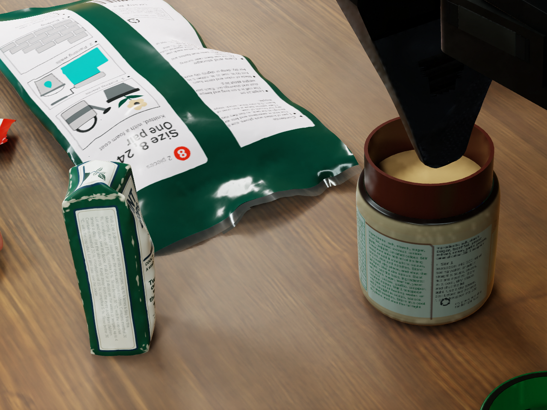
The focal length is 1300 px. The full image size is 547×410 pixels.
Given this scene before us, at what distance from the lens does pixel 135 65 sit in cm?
77.2

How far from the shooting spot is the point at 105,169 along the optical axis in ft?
1.871

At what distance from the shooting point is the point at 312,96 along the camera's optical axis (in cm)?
79.1

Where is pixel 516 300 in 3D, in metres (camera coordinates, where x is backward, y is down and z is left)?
(-0.631, 0.047, -0.118)

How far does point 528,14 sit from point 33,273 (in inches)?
15.76

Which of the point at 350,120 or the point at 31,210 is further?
the point at 350,120

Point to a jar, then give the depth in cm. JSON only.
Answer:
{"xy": [414, 276], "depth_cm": 59.7}

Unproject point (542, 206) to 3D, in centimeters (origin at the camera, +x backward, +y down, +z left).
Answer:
(-69.1, 0.1, -14.3)

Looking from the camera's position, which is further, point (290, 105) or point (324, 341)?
point (290, 105)

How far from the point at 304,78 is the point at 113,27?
12.3 cm

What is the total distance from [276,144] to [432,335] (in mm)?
158

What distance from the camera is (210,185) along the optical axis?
70.4cm

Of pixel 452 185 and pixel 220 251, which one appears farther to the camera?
pixel 220 251

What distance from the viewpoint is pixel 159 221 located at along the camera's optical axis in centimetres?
68.3

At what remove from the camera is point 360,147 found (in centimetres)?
74.4

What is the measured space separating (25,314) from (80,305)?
27mm

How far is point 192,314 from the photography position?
0.636 metres

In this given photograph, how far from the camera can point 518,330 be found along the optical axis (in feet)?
2.015
